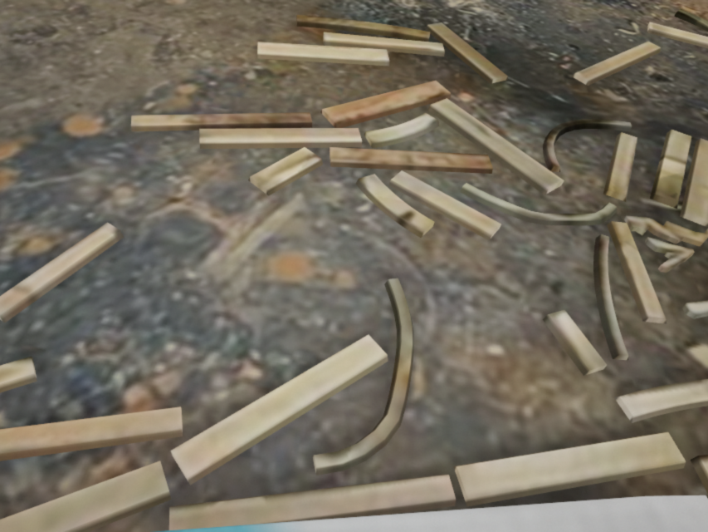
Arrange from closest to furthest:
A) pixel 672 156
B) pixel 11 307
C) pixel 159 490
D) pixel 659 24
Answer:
1. pixel 159 490
2. pixel 11 307
3. pixel 672 156
4. pixel 659 24

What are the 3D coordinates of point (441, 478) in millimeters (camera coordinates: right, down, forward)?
(17, 40, 117)

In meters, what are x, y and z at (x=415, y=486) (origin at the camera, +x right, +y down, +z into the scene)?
(0.011, 0.041, 0.115)

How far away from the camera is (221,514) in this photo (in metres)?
0.107

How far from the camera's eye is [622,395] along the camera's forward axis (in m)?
0.136

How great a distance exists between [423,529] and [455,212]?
8.9cm

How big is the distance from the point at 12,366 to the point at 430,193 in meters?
0.112

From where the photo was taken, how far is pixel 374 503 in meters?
0.112

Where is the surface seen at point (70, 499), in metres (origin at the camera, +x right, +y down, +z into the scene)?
(-0.049, 0.041, 0.105)

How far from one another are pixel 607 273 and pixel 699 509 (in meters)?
0.061

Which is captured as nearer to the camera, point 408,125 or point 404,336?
point 404,336

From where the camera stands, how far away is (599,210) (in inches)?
6.97

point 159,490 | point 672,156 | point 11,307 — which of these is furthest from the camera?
point 672,156

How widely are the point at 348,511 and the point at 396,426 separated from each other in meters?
0.020

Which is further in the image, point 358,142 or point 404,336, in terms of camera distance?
point 358,142

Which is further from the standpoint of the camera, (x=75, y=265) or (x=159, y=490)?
(x=75, y=265)

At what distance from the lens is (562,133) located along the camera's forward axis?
204mm

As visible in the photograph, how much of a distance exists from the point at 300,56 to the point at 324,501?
15.7cm

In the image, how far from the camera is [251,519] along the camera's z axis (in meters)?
0.107

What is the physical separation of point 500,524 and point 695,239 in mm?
109

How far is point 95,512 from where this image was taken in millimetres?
104

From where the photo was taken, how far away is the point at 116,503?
0.106 metres

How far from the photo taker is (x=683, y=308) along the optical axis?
0.513ft
